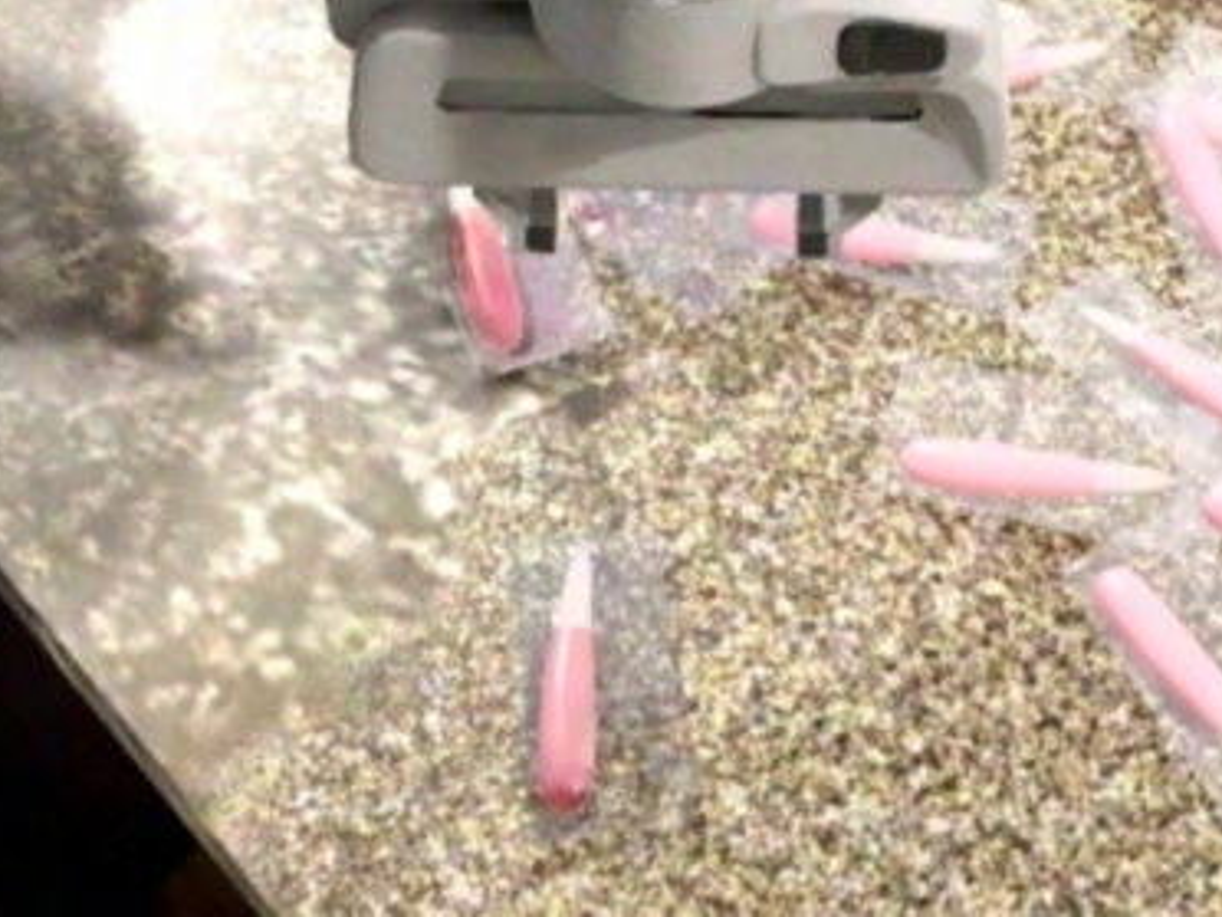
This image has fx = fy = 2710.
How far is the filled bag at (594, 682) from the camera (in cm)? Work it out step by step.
True span ≈ 5.6 cm
Opposite edges: (515, 690), (675, 674)
Span in the image = √((675 - 515)² + (690 - 674)²) = 161 px
Depth = focal length × true span / span in the image = 2710 × 5.6 / 161 = 94.3 cm
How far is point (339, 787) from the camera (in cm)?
92.5
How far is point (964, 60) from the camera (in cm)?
76.0
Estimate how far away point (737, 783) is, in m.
0.928
